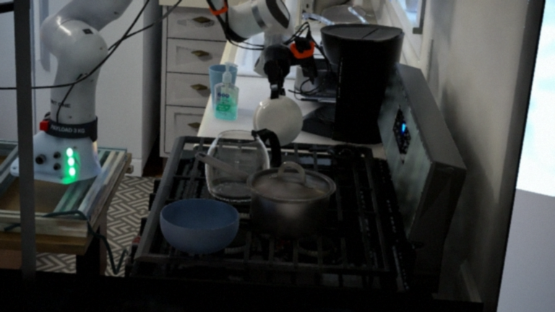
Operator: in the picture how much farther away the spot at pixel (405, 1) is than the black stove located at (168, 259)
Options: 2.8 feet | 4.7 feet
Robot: 4.7 feet
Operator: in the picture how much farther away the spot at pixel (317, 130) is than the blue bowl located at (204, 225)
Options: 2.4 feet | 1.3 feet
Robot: 2.4 feet
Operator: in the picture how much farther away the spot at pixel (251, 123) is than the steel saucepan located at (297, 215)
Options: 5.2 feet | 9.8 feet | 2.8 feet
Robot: 2.8 feet
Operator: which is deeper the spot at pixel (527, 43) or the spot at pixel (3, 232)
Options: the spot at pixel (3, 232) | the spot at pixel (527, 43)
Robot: the spot at pixel (3, 232)
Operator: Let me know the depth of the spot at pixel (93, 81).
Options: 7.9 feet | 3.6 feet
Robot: 7.9 feet
